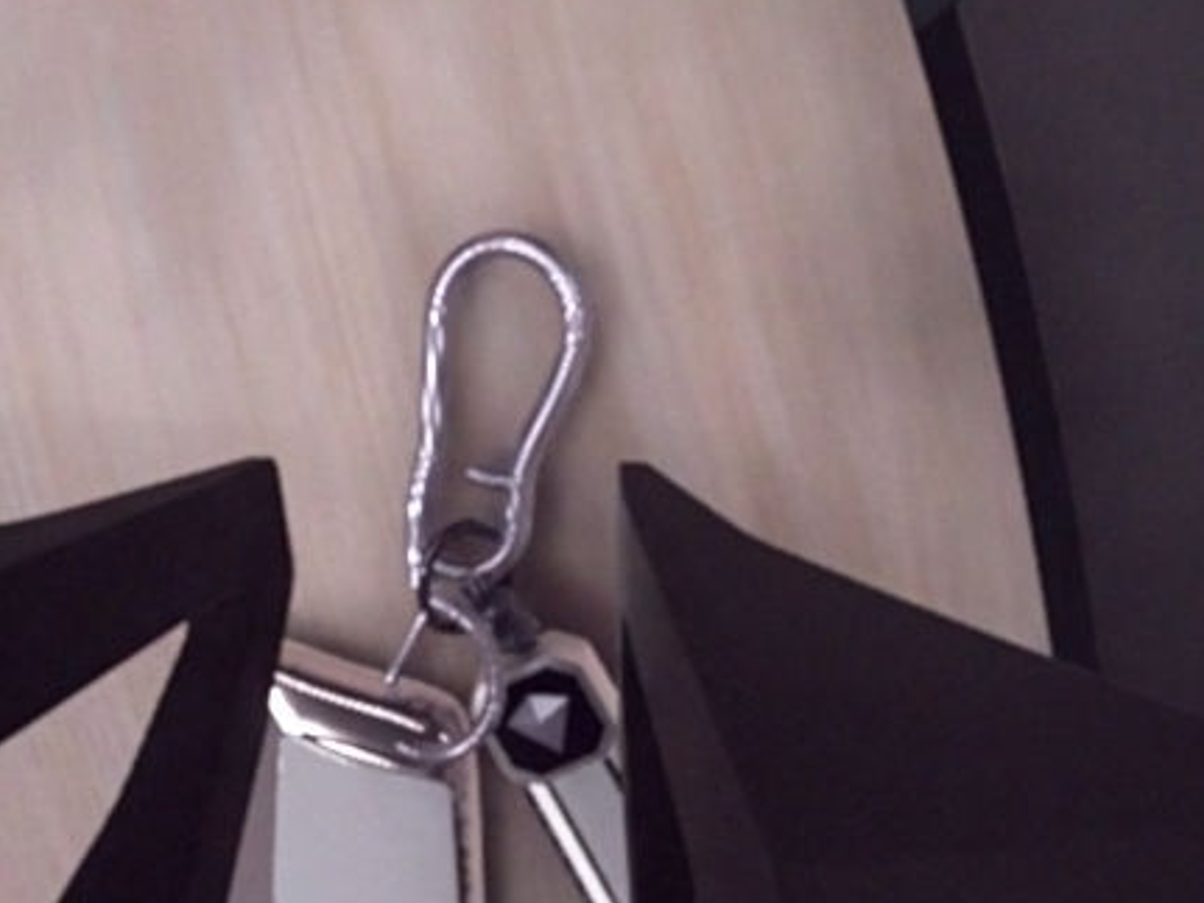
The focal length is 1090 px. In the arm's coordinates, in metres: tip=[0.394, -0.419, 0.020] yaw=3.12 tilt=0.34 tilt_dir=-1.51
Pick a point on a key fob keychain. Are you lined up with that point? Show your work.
Key fob keychain: at (403, 887)
Spot straight below the gripper: (501, 447)
Error right in the image: about -0.013 m
Error up in the image: about -0.060 m
Image right, in the arm's axes = (cos(yaw), sin(yaw)) = (cos(3.12), sin(3.12)) = (-1.000, 0.022)
Image up, in the arm's axes = (-sin(yaw), cos(yaw)) = (-0.022, -1.000)
Move = error right * image right + error up * image up = -0.013 * (-1.000, 0.022) + (-0.060) * (-0.022, -1.000) = (0.014, 0.060) m
New position = tip + move = (0.394, -0.419) + (0.014, 0.060) = (0.408, -0.359) m
Distance to move = sqrt(0.014^2 + 0.060^2) = 0.062 m
Lined up (within 0.02 m)? 0.062 >= 0.02, so no
